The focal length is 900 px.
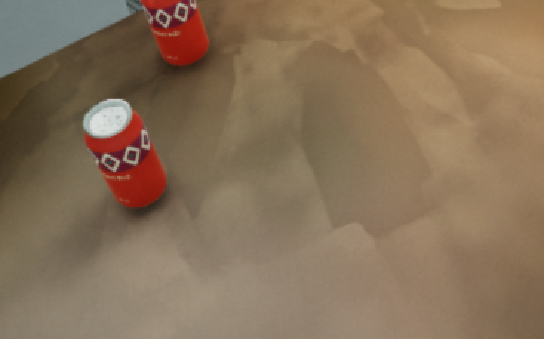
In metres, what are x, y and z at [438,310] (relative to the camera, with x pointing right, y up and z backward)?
(0.156, -0.132, -0.856)

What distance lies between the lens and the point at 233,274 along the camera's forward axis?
93.1cm

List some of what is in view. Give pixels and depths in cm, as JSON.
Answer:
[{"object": "red can", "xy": [168, 22], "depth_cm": 110.4}]

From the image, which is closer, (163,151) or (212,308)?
(212,308)

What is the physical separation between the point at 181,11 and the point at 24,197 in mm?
295

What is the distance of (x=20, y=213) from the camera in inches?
41.38

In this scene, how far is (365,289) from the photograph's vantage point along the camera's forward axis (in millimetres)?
887

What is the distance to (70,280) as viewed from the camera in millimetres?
970

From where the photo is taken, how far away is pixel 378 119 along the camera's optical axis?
1033mm

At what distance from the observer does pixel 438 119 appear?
1.015 metres

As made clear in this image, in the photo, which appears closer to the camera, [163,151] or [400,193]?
[400,193]

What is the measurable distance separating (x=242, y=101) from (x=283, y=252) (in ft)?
0.789

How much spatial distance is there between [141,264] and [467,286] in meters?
0.341

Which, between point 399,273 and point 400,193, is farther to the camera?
point 400,193

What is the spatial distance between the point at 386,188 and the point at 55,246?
373 mm

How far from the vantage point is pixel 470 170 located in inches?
37.67

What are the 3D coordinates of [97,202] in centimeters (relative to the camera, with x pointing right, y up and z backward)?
(-20.3, -3.8, -103.8)

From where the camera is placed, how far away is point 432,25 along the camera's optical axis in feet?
3.671
